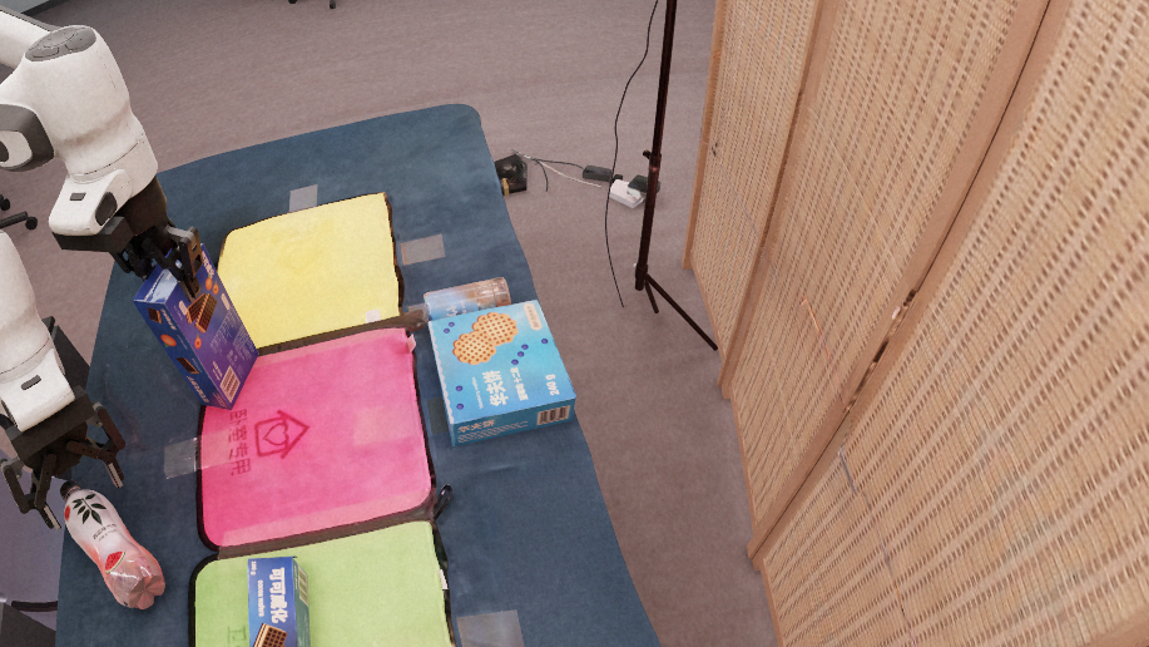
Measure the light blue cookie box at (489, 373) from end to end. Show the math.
Real size: about 15.0 cm
Edge pixels: (439, 384), (561, 358)
Size in pixels = sqrt((561 - 439)^2 + (384 - 358)^2) = 125 px
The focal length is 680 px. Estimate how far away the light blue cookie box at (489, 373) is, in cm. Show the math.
Distance = focal length * real size / size in pixels = 680 * 15.0 / 125 = 81.6 cm
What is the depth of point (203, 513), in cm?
76.6
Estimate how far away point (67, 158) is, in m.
0.516
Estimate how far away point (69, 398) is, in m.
0.527
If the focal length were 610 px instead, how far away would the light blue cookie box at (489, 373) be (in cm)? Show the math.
Distance = focal length * real size / size in pixels = 610 * 15.0 / 125 = 73.2 cm
